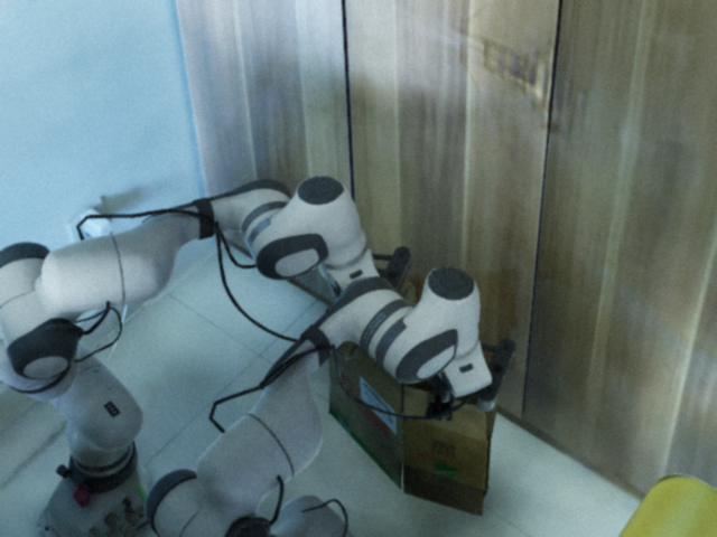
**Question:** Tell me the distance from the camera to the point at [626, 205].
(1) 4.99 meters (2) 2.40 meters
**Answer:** 2

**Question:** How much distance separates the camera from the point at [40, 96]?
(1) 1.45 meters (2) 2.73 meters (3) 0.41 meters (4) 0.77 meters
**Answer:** 2

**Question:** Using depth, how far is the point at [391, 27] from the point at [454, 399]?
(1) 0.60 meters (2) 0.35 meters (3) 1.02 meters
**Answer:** 1

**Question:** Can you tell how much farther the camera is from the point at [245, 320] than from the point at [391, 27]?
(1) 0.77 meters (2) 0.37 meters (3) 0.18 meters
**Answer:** 1

